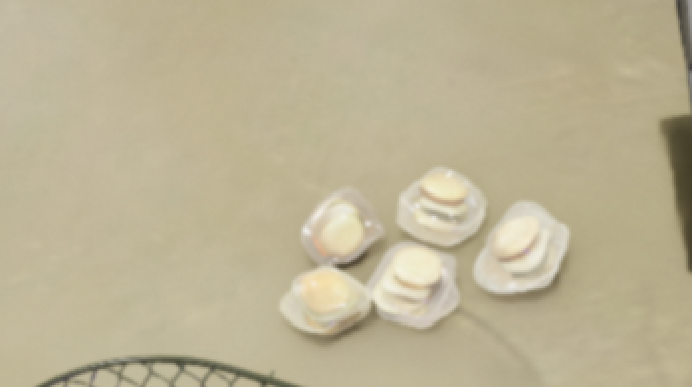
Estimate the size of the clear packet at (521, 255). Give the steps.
True size ≈ 4.7 cm
Edges: (501, 294), (546, 210)
Size in pixels = √((546 - 501)² + (294 - 210)²) = 95 px
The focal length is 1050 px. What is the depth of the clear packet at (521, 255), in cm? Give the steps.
Distance = focal length · true size / size in pixels = 1050 · 4.7 / 95 = 51.9 cm
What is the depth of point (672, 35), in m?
0.625
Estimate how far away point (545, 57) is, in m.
0.632
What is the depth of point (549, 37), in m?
0.642
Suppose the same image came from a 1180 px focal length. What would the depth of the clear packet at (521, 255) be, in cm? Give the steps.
Distance = focal length · true size / size in pixels = 1180 · 4.7 / 95 = 58.4 cm
